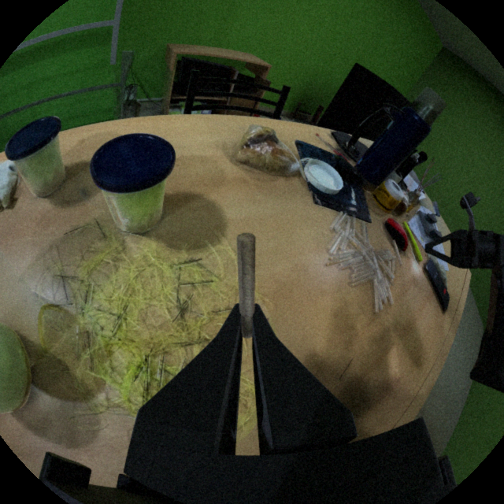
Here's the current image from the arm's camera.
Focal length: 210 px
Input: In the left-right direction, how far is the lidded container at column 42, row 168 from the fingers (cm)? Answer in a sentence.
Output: The arm's lateral step to align the jaws with the lidded container at column 42, row 168 is 30.9 centimeters left.
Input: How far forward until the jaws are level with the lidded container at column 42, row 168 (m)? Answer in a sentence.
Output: Counting only the direction the gripper points, the lidded container at column 42, row 168 is ahead of the jaw tips by 0.154 meters.
